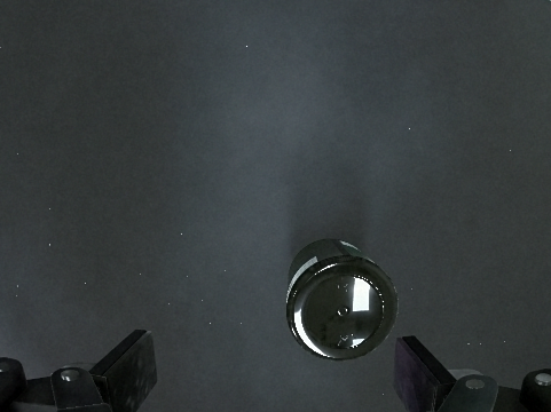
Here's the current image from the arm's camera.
Q1. How much farther forward along the tool axis is the surface at (290, 294) than the fingertips?
(a) 10.5 centimetres
(b) 6.2 centimetres
(c) 17.9 centimetres
(d) 30.5 centimetres
A1. b

Q2. L/R offset to the surface at (87, 115) from the tips?
(a) left: 19.5 centimetres
(b) right: 19.5 centimetres
A2. a

Q3. What's the distance from the claw tips to the surface at (100, 221)?
(a) 54.2 centimetres
(b) 25.1 centimetres
(c) 117.1 centimetres
(d) 11.6 centimetres
A3. b

Q4. Which direction and how far sideways to align the fingertips with the surface at (290, 294)?
A4. right: 0.6 centimetres

Q5. Question for the scene: gripper goes 30 centimetres ahead in its facing direction — is the surface at (87, 115) still beyond it?
(a) Yes
(b) No
A5. b

